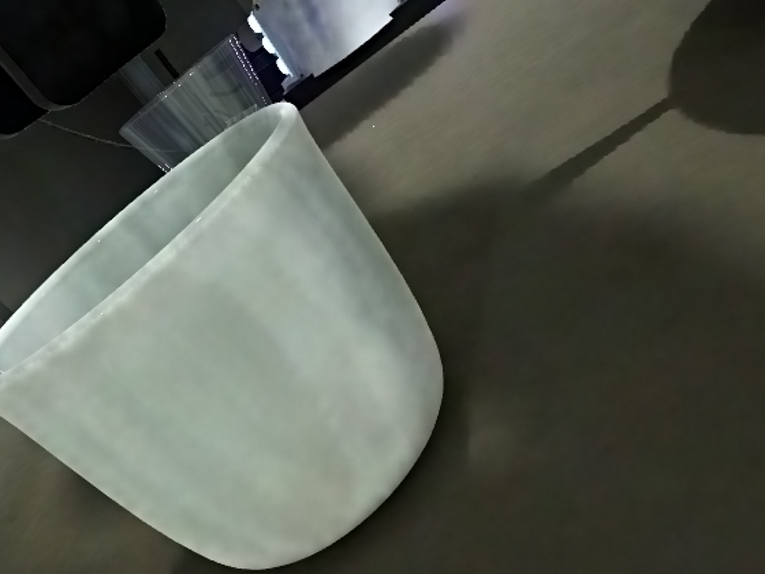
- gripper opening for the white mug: 0.076 meters
